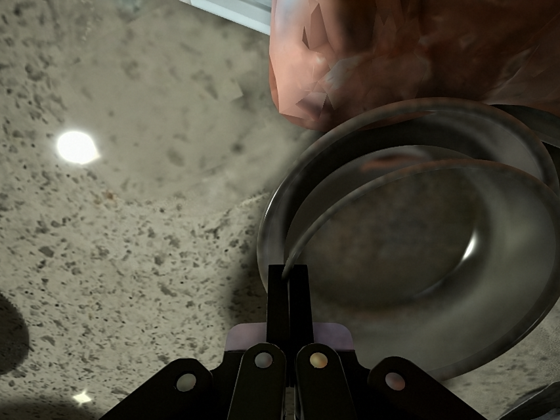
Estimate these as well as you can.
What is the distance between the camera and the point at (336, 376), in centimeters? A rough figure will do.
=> Around 8 cm.
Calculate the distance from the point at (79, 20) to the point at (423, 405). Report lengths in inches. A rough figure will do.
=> roughly 7 in
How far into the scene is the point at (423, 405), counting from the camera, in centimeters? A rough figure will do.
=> Close to 7 cm.
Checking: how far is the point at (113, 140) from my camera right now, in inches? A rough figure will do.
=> Around 5 in.
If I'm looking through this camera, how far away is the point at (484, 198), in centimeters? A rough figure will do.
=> I'd say 14 cm.
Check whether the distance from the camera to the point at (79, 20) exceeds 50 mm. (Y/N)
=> Y
